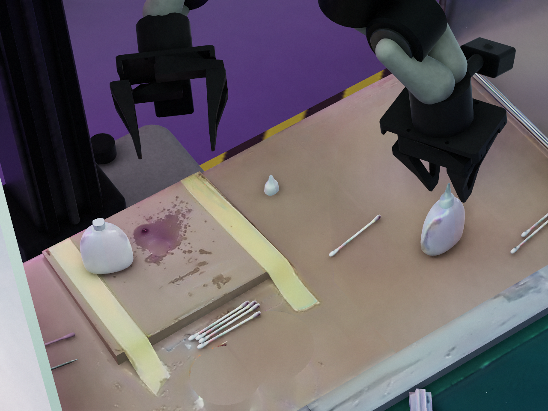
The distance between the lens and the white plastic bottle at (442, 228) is 177 centimetres.
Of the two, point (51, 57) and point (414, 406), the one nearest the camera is point (414, 406).
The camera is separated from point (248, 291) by 179 centimetres.
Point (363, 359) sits 173 centimetres from the camera.
